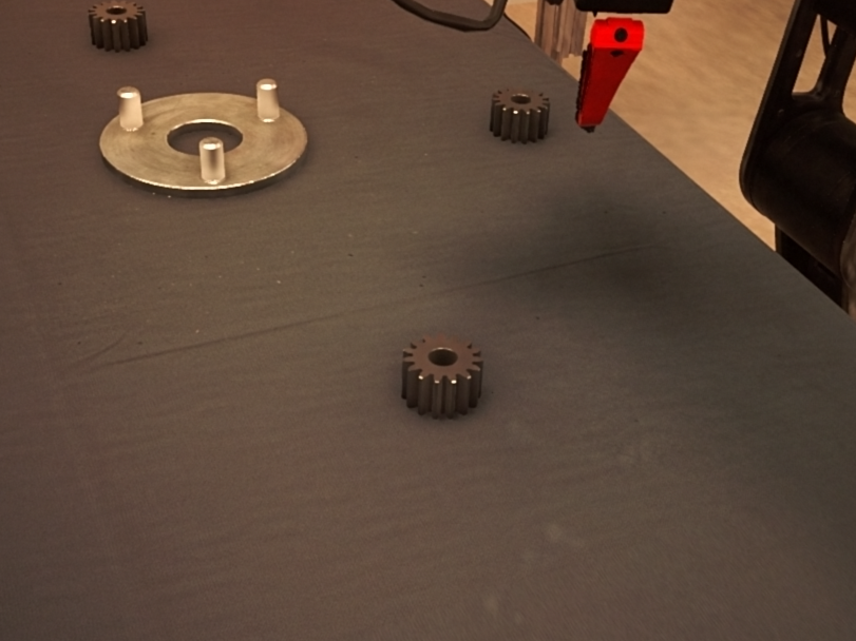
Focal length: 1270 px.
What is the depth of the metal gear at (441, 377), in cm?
69.7
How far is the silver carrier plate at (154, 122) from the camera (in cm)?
84.1
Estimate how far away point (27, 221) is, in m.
0.781
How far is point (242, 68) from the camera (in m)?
0.977
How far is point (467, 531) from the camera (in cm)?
59.8
